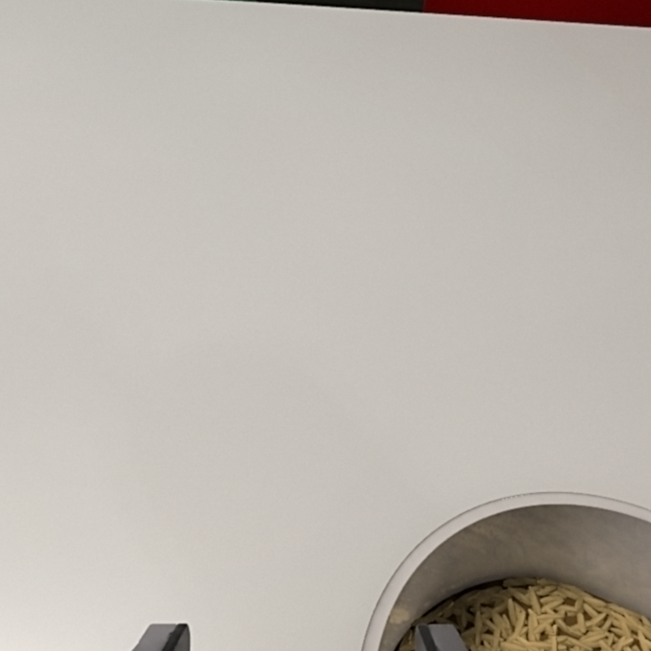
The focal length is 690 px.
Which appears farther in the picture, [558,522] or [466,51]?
[466,51]

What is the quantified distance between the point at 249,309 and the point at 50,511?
122 millimetres

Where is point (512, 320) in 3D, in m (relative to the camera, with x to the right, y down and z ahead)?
(0.085, -0.002, 0.312)

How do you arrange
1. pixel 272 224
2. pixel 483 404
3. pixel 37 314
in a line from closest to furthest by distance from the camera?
pixel 483 404
pixel 37 314
pixel 272 224

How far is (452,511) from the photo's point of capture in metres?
0.246

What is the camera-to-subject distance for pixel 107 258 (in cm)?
35.0

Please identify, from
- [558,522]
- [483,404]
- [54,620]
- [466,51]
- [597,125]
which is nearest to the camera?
[558,522]

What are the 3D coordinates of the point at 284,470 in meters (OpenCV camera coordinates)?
(-0.016, 0.055, 0.259)

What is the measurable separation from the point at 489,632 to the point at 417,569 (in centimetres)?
3.9

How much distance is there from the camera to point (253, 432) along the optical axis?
27.2 centimetres

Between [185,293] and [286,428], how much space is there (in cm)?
9.6

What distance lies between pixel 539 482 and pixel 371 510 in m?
0.063

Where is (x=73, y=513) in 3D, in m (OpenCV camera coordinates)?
(-0.092, 0.068, 0.249)

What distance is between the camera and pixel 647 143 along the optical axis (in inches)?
16.29

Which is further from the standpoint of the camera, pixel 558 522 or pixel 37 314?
pixel 37 314

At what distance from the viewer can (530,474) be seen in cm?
25.6

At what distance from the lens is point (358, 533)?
0.790ft

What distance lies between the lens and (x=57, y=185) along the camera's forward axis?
39.7 centimetres

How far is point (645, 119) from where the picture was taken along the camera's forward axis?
17.05 inches

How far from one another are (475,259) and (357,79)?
0.664 feet

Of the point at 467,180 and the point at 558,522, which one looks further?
the point at 467,180

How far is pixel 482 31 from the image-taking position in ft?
1.740

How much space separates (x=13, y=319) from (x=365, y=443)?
6.96 inches
